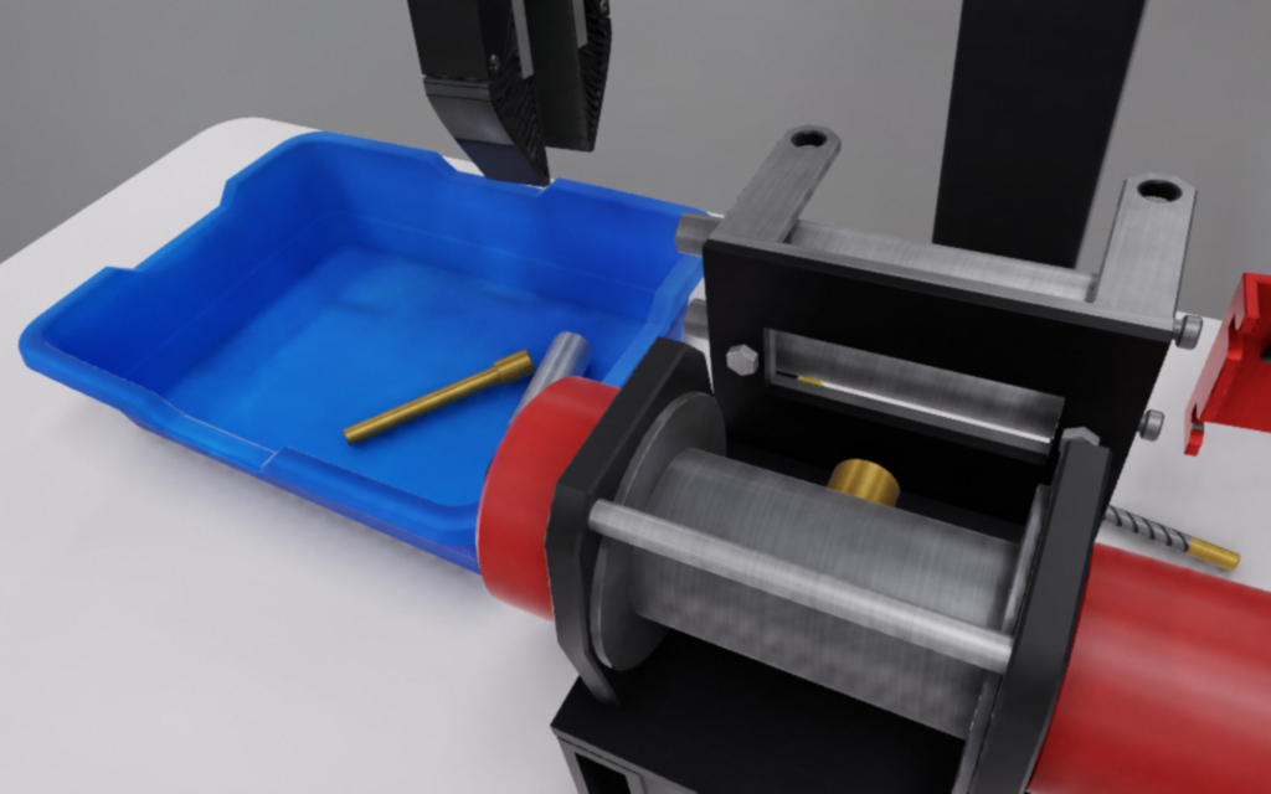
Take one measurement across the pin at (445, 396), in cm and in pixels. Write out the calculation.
Physical size: about 10.9 cm
Endpoints: (346, 439), (530, 360)
Size in the image = sqrt((530 - 346)^2 + (439 - 360)^2) = 200 px
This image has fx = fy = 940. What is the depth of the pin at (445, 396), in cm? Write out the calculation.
Distance = focal length * physical size / size in the image = 940 * 10.9 / 200 = 51.2 cm
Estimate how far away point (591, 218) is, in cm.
54.0
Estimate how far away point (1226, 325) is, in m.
0.302
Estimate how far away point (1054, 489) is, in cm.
20.8
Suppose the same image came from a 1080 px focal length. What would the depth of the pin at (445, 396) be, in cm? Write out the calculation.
Distance = focal length * physical size / size in the image = 1080 * 10.9 / 200 = 58.9 cm
